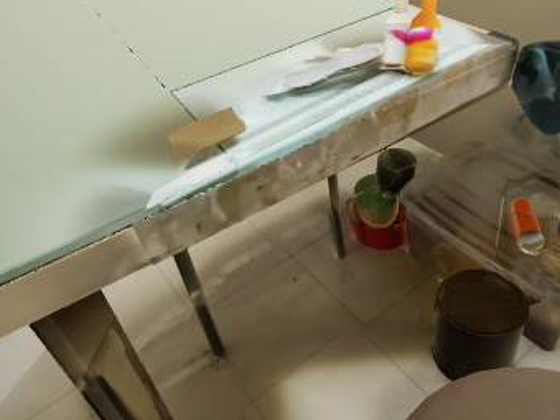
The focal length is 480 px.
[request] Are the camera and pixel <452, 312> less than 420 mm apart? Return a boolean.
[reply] False
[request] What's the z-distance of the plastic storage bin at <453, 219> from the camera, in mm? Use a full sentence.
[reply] The plastic storage bin at <453, 219> lies at roughly 1090 mm from the camera.
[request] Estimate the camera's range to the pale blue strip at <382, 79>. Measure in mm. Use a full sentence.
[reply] The depth of the pale blue strip at <382, 79> is 404 mm.
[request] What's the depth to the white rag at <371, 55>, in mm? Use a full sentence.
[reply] The camera sees the white rag at <371, 55> at a depth of 406 mm.
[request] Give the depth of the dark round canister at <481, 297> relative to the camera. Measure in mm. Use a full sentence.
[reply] Along the camera's viewing axis, the dark round canister at <481, 297> is 963 mm out.
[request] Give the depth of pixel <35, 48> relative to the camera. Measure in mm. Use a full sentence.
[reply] Seen from the camera, pixel <35, 48> lies at a depth of 590 mm.
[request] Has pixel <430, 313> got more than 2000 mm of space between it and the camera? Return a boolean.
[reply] False
